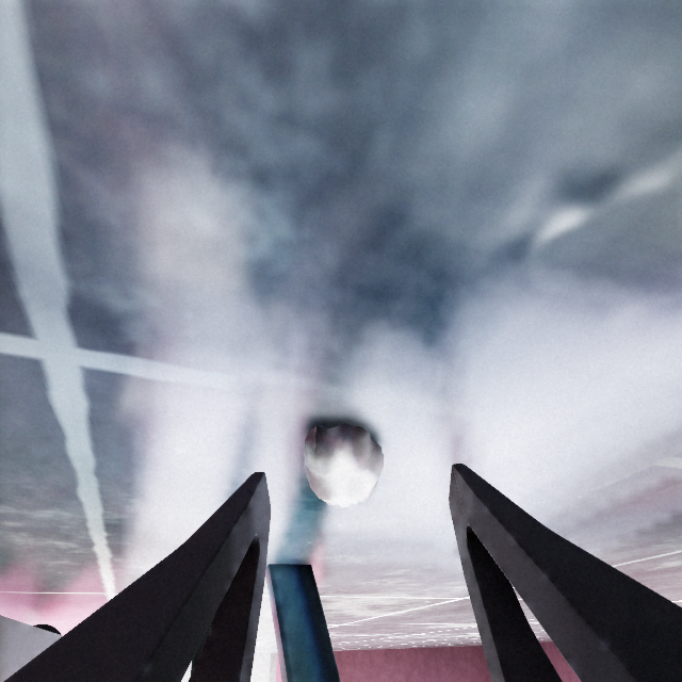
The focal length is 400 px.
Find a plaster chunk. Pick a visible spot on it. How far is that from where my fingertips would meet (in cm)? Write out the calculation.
Where the fingertips would meet: at (359, 486), depth ≈ 10.6 cm
Plaster chunk: at (346, 457), depth ≈ 12.2 cm
Forward = object depth − fingertip depth = 12.2 − 10.6 = 1.6 cm
Right of the fingertips ≈ -0.3 cm
Down from the fingertips ≈ -0.3 cm
Total distance = √(forward² + right² + down²) = √(1.6² + (-0.3)² + (-0.3)²) = 1.7 cm
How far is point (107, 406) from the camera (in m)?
0.111
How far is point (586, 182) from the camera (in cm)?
6.3
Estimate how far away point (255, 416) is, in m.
0.118
